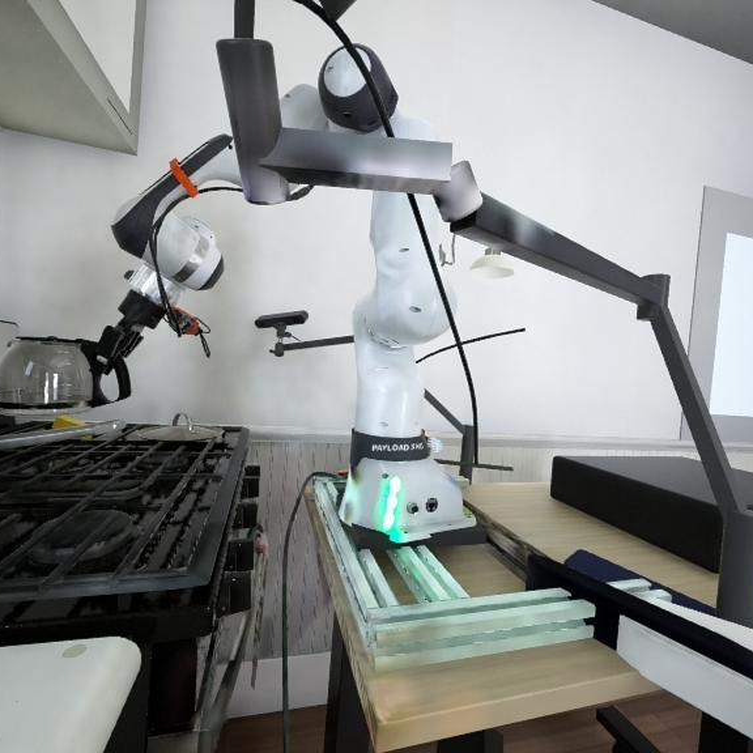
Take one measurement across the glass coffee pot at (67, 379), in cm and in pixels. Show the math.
Real size ≈ 13.4 cm
Opposite edges: (63, 342), (63, 415)
Size in pixels = 415 - 342 = 73 px
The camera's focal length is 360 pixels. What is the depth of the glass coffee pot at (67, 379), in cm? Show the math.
Depth = focal length * real size / size in pixels = 360 * 13.4 / 73 = 66.1 cm
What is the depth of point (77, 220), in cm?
100.7
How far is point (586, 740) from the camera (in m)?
1.169
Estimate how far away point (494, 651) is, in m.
0.380
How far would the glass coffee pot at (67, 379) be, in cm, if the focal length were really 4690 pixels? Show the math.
Depth = focal length * real size / size in pixels = 4690 * 13.4 / 73 = 860.9 cm
